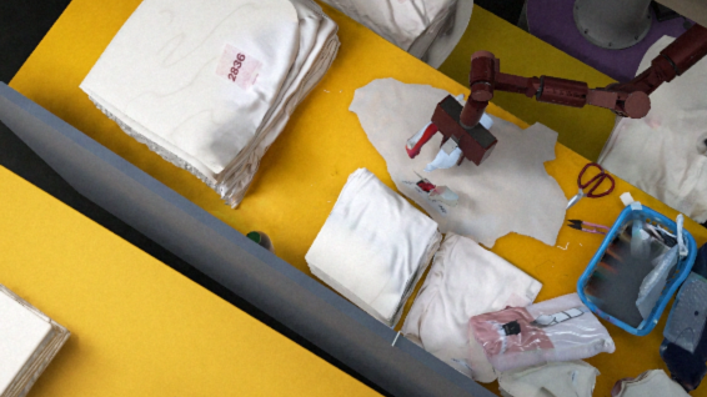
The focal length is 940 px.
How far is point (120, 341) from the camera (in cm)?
228.4
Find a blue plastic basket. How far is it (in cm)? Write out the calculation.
Location: (688, 261)
Opposite edges: (610, 322), (664, 214)
Apparent size = √((664 - 610)² + (322 - 214)²) = 121 px
Actual size ≈ 30.2 cm
Distance from the camera = focal length × actual size / apparent size = 940 × 30.2 / 121 = 234.6 cm
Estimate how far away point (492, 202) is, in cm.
239.0
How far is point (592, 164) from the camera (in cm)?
242.2
